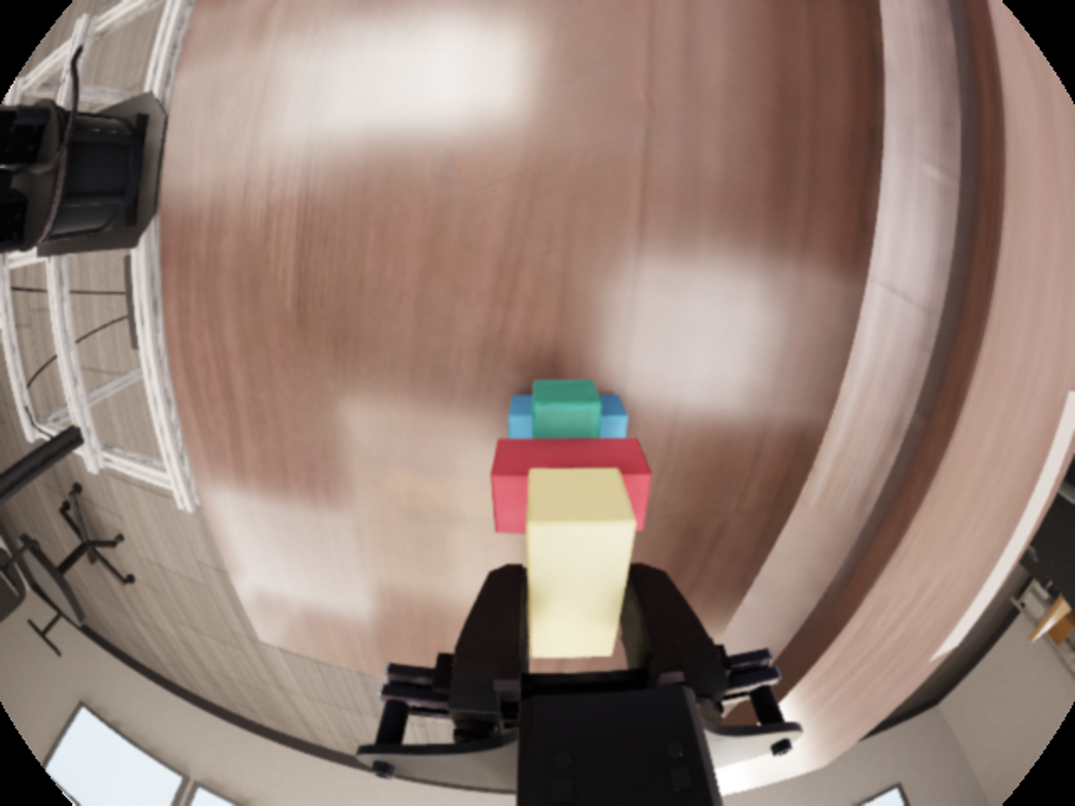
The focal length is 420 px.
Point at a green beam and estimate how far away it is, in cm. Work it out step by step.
Position in the image: (553, 397)
Endpoints: (532, 408), (600, 408)
Size in the image = 600 - 532 = 68 px
Real size: about 2.8 cm
Depth = focal length * real size / size in the image = 420 * 2.8 / 68 = 17.3 cm
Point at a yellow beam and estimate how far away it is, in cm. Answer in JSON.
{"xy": [595, 541], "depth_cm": 10.6}
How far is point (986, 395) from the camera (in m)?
0.096
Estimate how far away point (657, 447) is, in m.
0.247
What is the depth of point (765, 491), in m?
0.260
